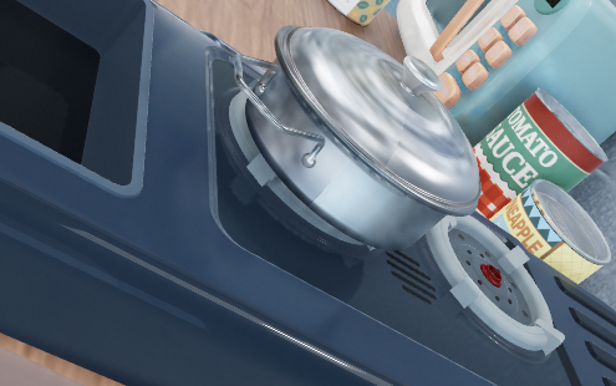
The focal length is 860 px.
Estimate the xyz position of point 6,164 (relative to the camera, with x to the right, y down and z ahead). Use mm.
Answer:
(-79, -7, 222)

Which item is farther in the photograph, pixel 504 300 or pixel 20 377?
pixel 504 300

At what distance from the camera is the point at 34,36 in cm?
33.1

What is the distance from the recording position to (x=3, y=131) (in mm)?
228

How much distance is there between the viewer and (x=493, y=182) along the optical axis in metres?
0.57

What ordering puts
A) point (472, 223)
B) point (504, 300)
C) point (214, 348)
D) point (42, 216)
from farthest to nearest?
1. point (472, 223)
2. point (504, 300)
3. point (214, 348)
4. point (42, 216)

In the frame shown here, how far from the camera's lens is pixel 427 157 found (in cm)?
29.6

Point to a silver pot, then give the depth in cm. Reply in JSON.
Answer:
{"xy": [356, 213], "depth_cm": 29.4}

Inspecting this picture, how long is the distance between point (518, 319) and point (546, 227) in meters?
0.12

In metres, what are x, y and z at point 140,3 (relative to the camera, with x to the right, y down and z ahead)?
(-0.068, -0.077, 0.346)

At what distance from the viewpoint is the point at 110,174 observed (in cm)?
27.1

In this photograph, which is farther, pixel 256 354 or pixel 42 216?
pixel 256 354

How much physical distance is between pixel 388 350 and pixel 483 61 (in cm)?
37.5

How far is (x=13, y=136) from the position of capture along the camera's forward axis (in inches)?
9.04

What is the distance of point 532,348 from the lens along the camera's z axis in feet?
1.24

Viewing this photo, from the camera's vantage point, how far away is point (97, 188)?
0.24m

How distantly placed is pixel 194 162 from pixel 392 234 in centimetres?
7.4

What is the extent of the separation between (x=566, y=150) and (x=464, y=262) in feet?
0.63
